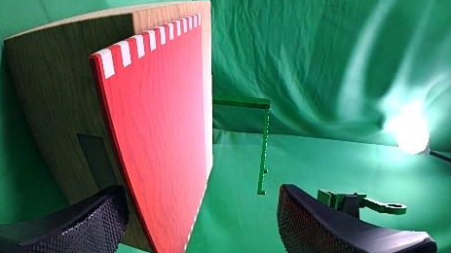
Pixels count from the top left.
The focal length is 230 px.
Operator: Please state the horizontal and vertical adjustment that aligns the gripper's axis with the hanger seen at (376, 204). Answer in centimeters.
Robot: Right 21.0 cm, down 8.9 cm.
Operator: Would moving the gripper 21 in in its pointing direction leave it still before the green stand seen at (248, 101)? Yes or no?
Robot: No.
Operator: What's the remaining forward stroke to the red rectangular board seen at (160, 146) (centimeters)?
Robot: 1.4 cm.
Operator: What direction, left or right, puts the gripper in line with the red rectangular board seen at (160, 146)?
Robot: Left.
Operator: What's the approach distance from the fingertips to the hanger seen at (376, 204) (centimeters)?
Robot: 10.2 cm.
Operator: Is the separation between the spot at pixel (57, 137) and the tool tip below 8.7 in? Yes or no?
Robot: Yes.
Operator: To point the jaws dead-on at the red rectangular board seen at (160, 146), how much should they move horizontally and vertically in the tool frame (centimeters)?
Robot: Left 2.1 cm, up 2.4 cm.
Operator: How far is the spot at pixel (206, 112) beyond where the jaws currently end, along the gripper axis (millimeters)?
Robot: 130 mm.
